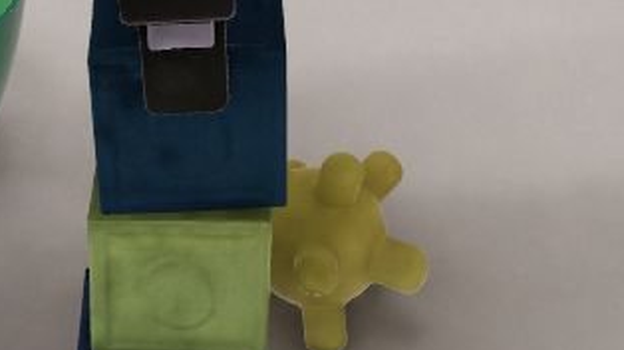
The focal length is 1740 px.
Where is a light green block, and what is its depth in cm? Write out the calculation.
Position in the image: (187, 279)
Opposite edges: (89, 262), (269, 269)
Size in the image = sqrt((269 - 89)**2 + (269 - 262)**2) = 180 px
True size ~ 5.3 cm
Distance from the camera = focal length * true size / size in the image = 1740 * 5.3 / 180 = 51.2 cm
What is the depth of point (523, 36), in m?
0.75
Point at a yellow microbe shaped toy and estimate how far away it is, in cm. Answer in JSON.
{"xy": [311, 255], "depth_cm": 56.8}
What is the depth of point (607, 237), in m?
0.64
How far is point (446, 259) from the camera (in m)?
0.64
